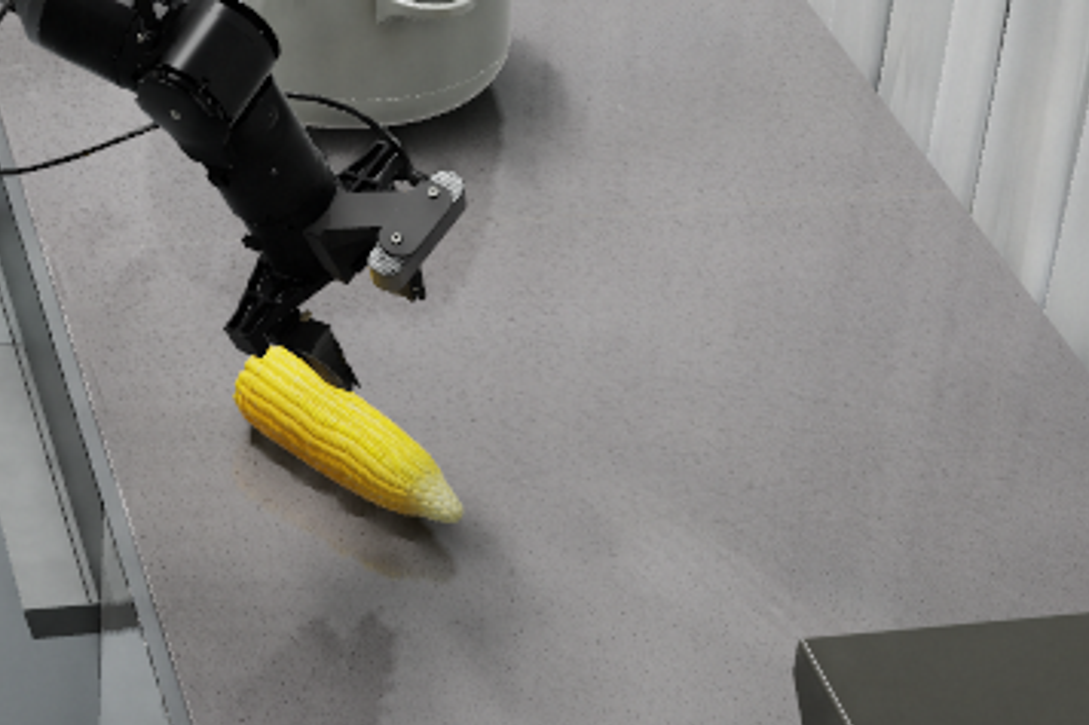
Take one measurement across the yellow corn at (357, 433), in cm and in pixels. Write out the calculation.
Physical size ~ 4.7 cm
Endpoints: (329, 476), (373, 410)
Size in pixels = sqrt((373 - 329)**2 + (476 - 410)**2) = 79 px
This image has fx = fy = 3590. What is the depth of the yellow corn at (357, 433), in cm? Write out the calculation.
Distance = focal length * physical size / size in pixels = 3590 * 4.7 / 79 = 213.6 cm
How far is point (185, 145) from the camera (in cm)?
190.1
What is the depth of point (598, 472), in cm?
214.6
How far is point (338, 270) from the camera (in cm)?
195.8
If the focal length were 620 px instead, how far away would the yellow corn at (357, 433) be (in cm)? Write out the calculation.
Distance = focal length * physical size / size in pixels = 620 * 4.7 / 79 = 36.9 cm
